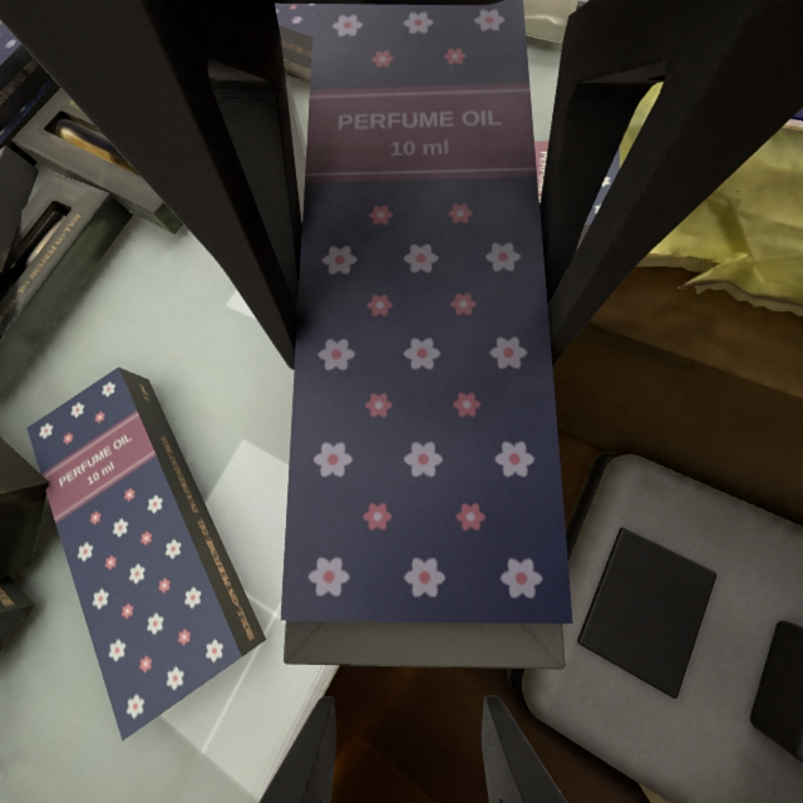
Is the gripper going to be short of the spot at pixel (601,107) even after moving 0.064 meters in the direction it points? Nope.
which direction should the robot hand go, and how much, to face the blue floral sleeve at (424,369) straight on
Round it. 0.00 meters to the right, 0.07 meters up.
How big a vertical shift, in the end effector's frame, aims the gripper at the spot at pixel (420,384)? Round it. 0.07 meters up.
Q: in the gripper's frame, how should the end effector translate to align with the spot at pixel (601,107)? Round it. 0.04 meters to the right, 0.13 meters up.
